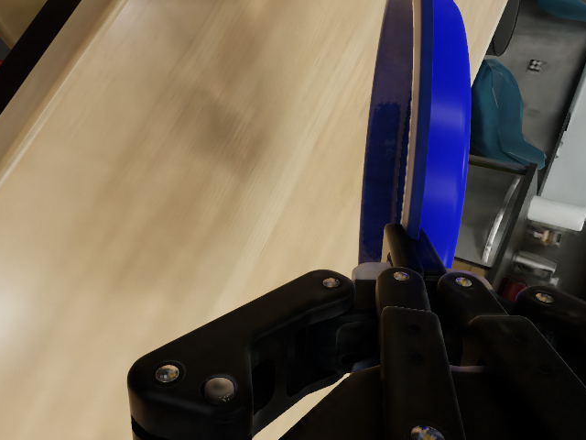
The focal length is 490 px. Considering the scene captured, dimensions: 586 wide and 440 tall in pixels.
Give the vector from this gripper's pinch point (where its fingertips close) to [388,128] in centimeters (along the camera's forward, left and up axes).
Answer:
(16.9, -2.9, 7.4)

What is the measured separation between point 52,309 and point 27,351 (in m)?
0.027

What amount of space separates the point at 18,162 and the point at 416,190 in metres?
0.207

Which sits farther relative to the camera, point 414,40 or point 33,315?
point 33,315

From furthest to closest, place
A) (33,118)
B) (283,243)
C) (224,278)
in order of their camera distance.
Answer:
1. (283,243)
2. (224,278)
3. (33,118)

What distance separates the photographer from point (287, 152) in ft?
1.459

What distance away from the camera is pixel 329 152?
50.7 centimetres

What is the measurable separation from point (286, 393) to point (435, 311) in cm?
4.4

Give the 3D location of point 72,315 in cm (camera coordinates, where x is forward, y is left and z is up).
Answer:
(30.2, 13.6, -5.9)

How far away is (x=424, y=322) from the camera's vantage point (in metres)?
0.097

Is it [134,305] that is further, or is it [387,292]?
[134,305]

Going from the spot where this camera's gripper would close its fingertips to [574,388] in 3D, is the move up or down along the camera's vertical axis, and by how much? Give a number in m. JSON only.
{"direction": "down", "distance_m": 0.018}

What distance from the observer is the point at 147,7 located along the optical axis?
290mm

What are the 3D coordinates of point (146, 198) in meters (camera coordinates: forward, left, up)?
(0.325, 0.098, 0.014)

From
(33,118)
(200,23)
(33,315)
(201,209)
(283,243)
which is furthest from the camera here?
(283,243)

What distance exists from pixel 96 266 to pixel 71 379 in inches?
3.01

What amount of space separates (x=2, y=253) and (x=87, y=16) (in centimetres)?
14.0

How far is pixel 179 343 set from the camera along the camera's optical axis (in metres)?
0.094

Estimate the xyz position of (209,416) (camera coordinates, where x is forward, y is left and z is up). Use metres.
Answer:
(0.079, 0.014, -0.032)

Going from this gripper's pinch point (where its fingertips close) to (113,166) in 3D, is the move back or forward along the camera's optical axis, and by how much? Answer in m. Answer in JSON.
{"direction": "forward", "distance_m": 0.128}

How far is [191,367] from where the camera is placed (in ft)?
0.288

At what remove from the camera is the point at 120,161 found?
0.989 ft

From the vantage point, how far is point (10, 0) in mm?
499

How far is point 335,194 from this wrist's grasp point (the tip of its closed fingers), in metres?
0.375

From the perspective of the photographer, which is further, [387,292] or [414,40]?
[414,40]

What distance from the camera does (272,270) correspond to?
476 millimetres

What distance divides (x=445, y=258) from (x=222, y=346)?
0.112 m
